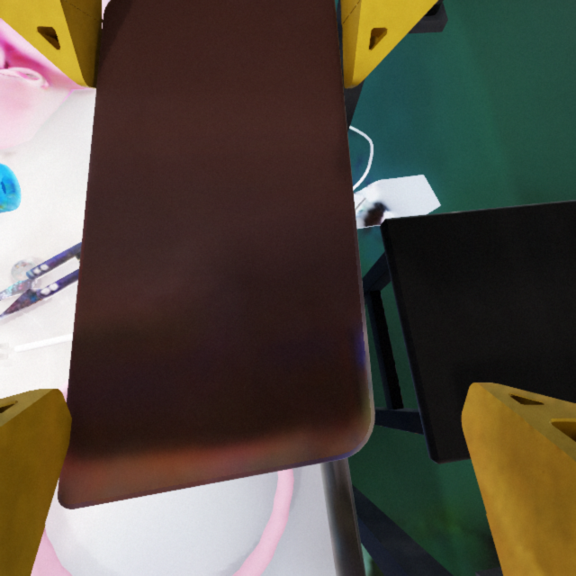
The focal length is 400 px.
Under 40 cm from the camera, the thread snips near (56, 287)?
yes

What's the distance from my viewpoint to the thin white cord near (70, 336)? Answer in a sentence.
The thin white cord near (70, 336) sits about 25.8 cm away.

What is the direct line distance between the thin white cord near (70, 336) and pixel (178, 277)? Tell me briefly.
19.0 cm or so.

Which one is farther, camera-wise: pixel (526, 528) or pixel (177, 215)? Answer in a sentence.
Pixel (177, 215) is further.

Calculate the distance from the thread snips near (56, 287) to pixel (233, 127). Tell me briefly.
Looks like 20.2 cm.

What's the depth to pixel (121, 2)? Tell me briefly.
12.8 cm or so.

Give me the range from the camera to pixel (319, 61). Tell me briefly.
Maybe 12.8 cm.

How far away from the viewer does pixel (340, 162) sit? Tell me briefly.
Close to 12.0 cm.

